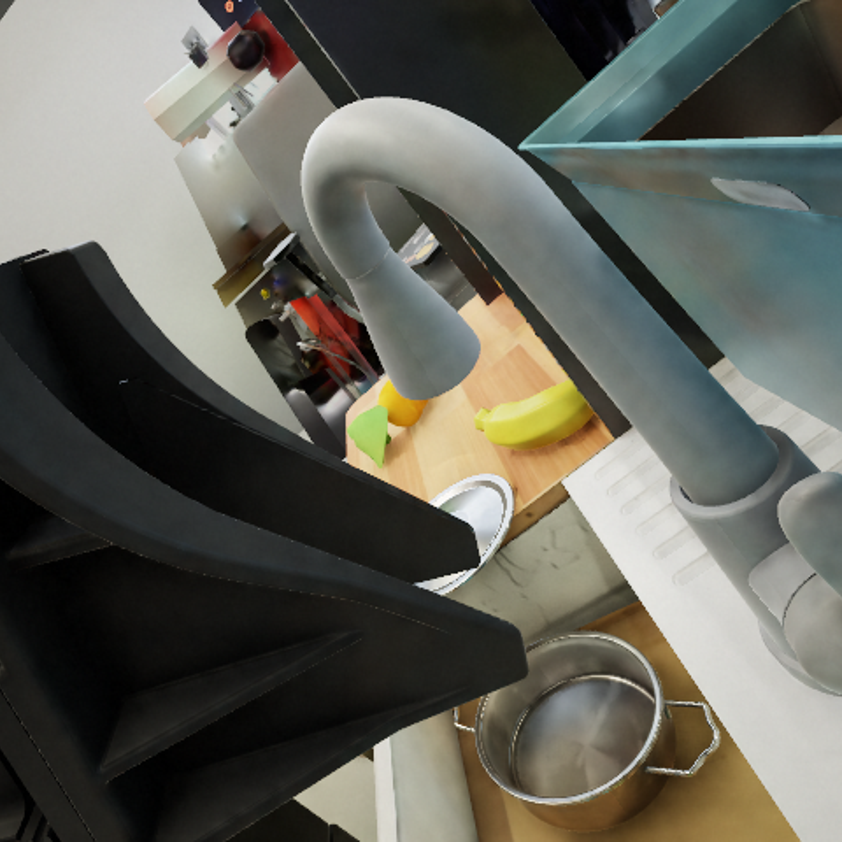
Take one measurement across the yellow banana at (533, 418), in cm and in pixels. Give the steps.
True span ≈ 3.1 cm
Edge pixels: (527, 398), (543, 447)
Span in the image = sqrt((543 - 527)^2 + (447 - 398)^2) = 52 px
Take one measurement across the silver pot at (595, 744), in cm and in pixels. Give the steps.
True span ≈ 9.1 cm
Edge pixels: (510, 795), (655, 672)
Span in the image = sqrt((655 - 510)^2 + (795 - 672)^2) = 190 px
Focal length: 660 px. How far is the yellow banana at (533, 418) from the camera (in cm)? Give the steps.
Distance from the camera = focal length * true span / span in the image = 660 * 3.1 / 52 = 39.3 cm
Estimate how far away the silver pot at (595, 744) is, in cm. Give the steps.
Distance from the camera = focal length * true span / span in the image = 660 * 9.1 / 190 = 31.6 cm
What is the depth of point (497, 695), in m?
0.370
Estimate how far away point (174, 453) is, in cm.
15.3
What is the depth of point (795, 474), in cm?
16.9
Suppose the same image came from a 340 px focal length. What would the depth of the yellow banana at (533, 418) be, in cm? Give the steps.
Distance from the camera = focal length * true span / span in the image = 340 * 3.1 / 52 = 20.3 cm
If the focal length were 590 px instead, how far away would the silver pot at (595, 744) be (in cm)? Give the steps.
Distance from the camera = focal length * true span / span in the image = 590 * 9.1 / 190 = 28.3 cm
